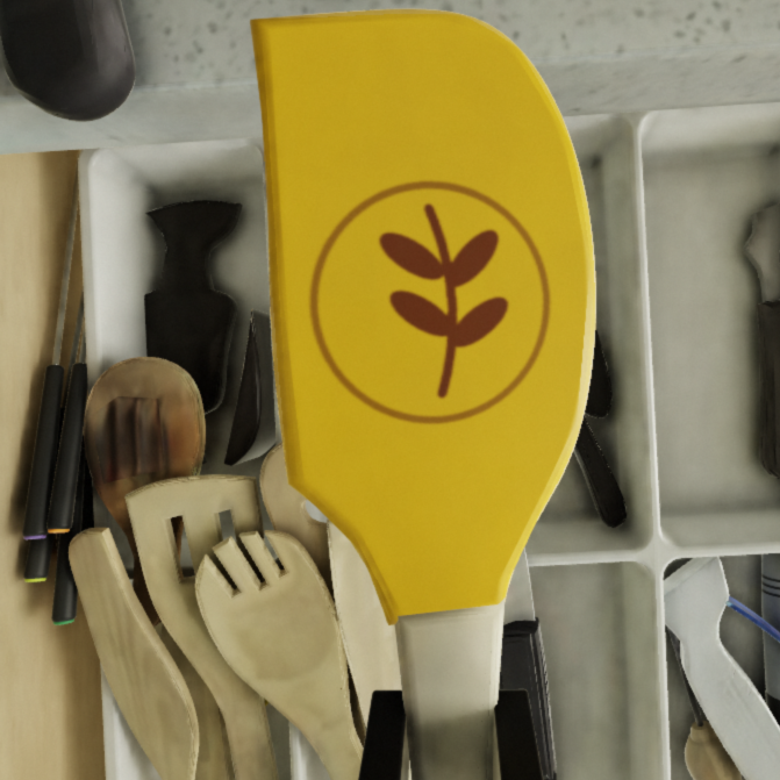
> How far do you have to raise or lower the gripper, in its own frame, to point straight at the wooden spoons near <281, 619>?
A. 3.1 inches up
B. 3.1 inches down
B. 3.1 inches down
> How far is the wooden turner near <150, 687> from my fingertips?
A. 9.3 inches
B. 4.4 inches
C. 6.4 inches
A. 9.3 inches
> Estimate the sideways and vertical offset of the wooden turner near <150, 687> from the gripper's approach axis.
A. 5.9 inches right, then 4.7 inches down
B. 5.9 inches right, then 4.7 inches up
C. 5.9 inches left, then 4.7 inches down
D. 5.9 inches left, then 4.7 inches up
C. 5.9 inches left, then 4.7 inches down
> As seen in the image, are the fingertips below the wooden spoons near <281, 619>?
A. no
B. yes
B. yes
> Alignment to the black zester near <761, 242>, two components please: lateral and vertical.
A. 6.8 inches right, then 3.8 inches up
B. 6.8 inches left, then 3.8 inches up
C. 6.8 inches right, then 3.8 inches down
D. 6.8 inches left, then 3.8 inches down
A. 6.8 inches right, then 3.8 inches up
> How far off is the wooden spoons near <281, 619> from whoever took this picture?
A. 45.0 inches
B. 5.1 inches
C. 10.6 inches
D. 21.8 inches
C. 10.6 inches
